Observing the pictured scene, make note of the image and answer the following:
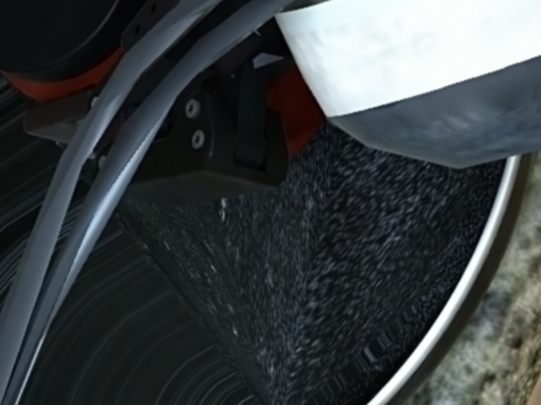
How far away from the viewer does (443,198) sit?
0.974m

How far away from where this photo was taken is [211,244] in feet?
3.312

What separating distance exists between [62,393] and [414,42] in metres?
0.396

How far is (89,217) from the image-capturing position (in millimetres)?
421

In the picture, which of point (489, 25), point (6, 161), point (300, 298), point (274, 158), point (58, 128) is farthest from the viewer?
point (6, 161)

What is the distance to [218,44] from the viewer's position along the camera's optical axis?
0.414 m

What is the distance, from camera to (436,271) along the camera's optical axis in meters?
0.968

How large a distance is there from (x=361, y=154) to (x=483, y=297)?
0.073m

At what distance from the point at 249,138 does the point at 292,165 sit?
147mm

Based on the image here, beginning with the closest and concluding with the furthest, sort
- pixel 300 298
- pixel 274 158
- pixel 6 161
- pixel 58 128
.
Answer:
1. pixel 274 158
2. pixel 58 128
3. pixel 300 298
4. pixel 6 161

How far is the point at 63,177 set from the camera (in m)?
0.424

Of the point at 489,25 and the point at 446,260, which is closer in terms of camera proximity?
the point at 489,25

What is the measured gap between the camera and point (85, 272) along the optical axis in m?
1.029

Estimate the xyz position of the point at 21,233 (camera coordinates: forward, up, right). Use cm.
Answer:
(104.5, -1.0, -8.2)

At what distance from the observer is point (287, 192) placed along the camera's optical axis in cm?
100.1

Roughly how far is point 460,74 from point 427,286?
32.5 cm

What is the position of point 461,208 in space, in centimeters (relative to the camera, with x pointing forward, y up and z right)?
(97.0, -0.2, 5.8)

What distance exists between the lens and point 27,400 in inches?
40.44

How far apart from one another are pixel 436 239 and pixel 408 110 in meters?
0.316

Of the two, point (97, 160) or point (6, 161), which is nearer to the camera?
point (97, 160)

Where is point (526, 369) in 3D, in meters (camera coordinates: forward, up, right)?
(0.971, -0.051, 0.078)

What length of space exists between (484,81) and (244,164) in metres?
0.214

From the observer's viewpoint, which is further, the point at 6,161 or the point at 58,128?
the point at 6,161
